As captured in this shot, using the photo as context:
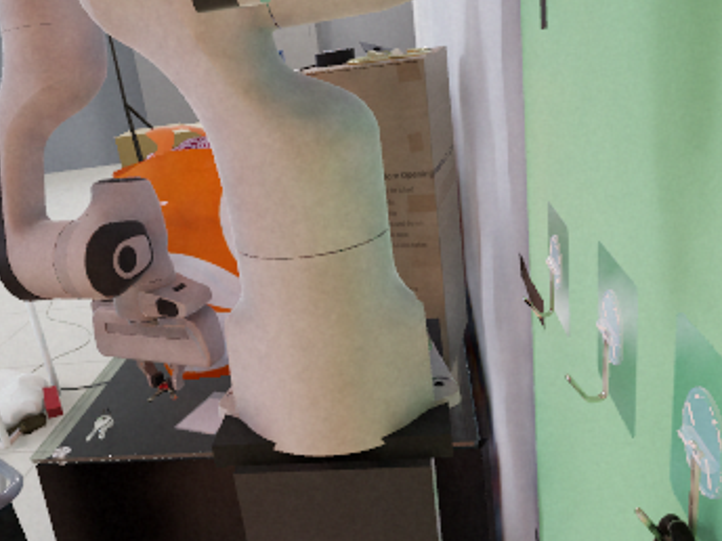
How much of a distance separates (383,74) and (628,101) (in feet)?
2.341

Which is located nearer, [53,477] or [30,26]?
[30,26]

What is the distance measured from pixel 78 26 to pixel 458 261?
2.027 feet

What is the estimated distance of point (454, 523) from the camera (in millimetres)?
917

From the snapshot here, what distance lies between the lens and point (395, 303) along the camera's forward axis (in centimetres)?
51.5

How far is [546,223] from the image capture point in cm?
39.9

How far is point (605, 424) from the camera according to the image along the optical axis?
0.975 feet

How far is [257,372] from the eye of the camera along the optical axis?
521 millimetres

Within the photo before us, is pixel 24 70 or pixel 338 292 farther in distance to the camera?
pixel 24 70

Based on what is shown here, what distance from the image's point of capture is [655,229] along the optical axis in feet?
0.707

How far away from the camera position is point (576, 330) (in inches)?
13.47

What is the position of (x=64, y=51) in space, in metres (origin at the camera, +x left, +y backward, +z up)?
(0.312, -0.756, 0.231)

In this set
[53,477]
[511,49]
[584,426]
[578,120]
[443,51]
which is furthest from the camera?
[443,51]

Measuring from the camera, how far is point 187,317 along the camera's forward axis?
0.915m

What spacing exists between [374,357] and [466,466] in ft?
1.433

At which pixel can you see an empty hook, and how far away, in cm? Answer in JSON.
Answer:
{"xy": [618, 323], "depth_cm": 25.8}

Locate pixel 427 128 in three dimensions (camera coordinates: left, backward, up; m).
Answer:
(-0.078, -0.928, 0.172)

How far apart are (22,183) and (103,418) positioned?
354mm
